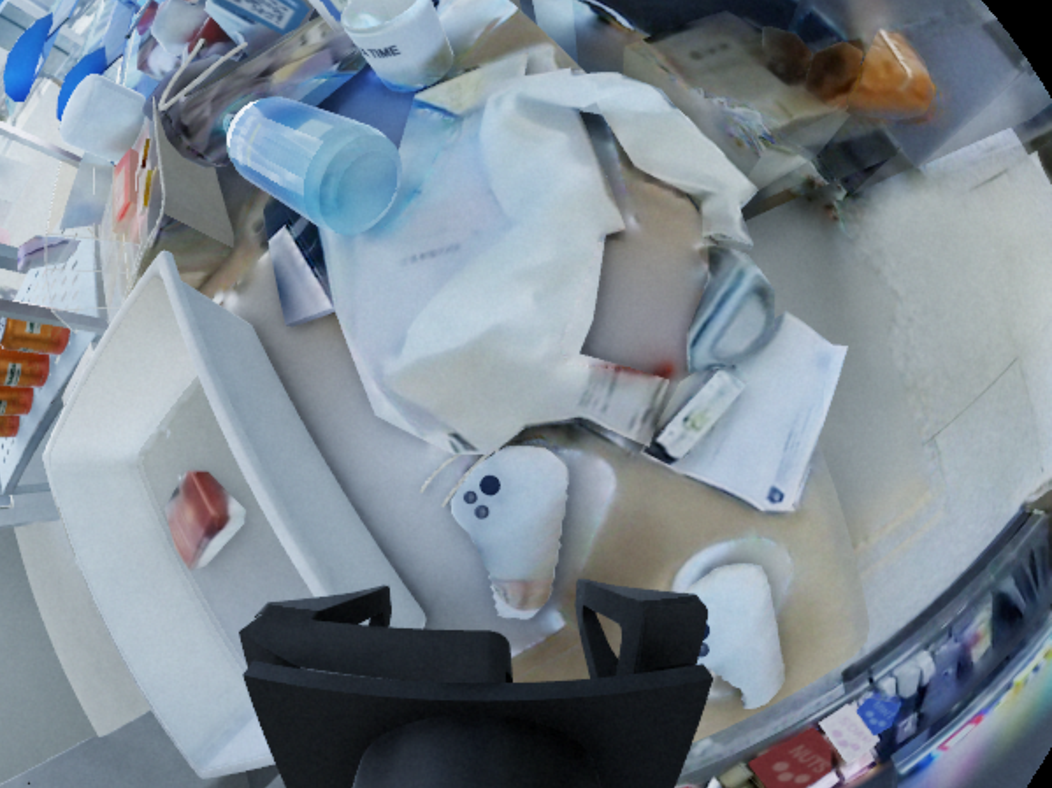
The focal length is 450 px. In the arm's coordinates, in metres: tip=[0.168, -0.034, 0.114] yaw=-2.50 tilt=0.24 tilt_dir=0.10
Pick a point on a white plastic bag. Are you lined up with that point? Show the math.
White plastic bag: at (469, 372)
Where the gripper would land: (518, 538)
Error right in the image ≈ -0.034 m
Error up in the image ≈ 0.109 m
Image right, in the arm's axes = (cos(yaw), sin(yaw)) = (cos(-2.50), sin(-2.50)) = (-0.801, -0.598)
Image up, in the arm's axes = (-sin(yaw), cos(yaw)) = (0.598, -0.801)
Move = error right * image right + error up * image up = -0.034 * (-0.801, -0.598) + 0.109 * (0.598, -0.801) = (0.092, -0.067) m
Target = tip + move = (0.168, -0.034) + (0.092, -0.067) = (0.260, -0.101) m
Distance to move = sqrt(0.092^2 + (-0.067)^2) = 0.114 m
Lined up (within 0.02 m)? 0.114 >= 0.02, so no
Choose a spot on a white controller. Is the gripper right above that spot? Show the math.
White controller: at (515, 485)
Where the gripper would land: (518, 538)
Error right in the image ≈ -0.002 m
Error up in the image ≈ 0.035 m
Image right, in the arm's axes = (cos(yaw), sin(yaw)) = (cos(-2.50), sin(-2.50)) = (-0.801, -0.598)
Image up, in the arm's axes = (-sin(yaw), cos(yaw)) = (0.598, -0.801)
Move = error right * image right + error up * image up = -0.002 * (-0.801, -0.598) + 0.035 * (0.598, -0.801) = (0.023, -0.027) m
Target = tip + move = (0.168, -0.034) + (0.023, -0.027) = (0.191, -0.061) m
Distance to move = sqrt(0.023^2 + (-0.027)^2) = 0.035 m
Lined up (within 0.02 m)? 0.035 >= 0.02, so no
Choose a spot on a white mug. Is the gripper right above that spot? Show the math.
White mug: at (385, 32)
Where the gripper would land: (518, 538)
Error right in the image ≈ -0.090 m
Error up in the image ≈ 0.381 m
Image right, in the arm's axes = (cos(yaw), sin(yaw)) = (cos(-2.50), sin(-2.50)) = (-0.801, -0.598)
Image up, in the arm's axes = (-sin(yaw), cos(yaw)) = (0.598, -0.801)
Move = error right * image right + error up * image up = -0.090 * (-0.801, -0.598) + 0.381 * (0.598, -0.801) = (0.300, -0.251) m
Target = tip + move = (0.168, -0.034) + (0.300, -0.251) = (0.468, -0.285) m
Distance to move = sqrt(0.300^2 + (-0.251)^2) = 0.391 m
Lined up (within 0.02 m)? 0.391 >= 0.02, so no
